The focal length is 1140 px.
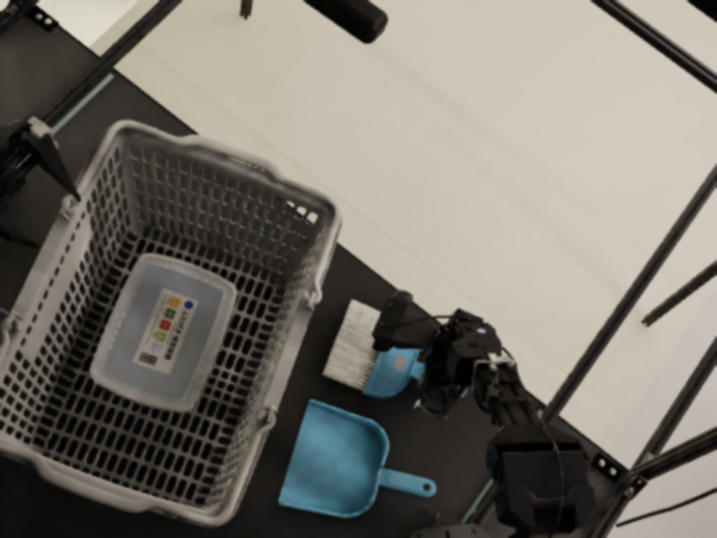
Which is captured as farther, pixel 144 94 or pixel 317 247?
pixel 144 94

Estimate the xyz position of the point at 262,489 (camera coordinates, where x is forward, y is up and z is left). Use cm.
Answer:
(158.9, -30.8, 13.4)

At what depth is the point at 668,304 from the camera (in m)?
2.476

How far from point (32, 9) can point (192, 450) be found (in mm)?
745

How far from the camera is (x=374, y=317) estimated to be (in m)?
1.677

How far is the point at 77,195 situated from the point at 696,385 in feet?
3.189

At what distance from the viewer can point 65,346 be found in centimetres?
161.4

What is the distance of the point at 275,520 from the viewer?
157.7cm

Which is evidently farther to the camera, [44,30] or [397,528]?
[44,30]

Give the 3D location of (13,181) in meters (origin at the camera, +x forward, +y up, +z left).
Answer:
(1.351, 0.104, 0.410)

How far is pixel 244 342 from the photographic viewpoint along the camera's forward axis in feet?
5.405

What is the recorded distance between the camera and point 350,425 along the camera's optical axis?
1.638 meters

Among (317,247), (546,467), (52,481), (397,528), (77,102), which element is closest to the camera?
(546,467)

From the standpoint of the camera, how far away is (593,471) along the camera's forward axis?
1677 mm

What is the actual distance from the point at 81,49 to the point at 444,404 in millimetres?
794

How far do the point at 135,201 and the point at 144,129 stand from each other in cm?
17.5

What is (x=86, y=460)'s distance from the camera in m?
1.555
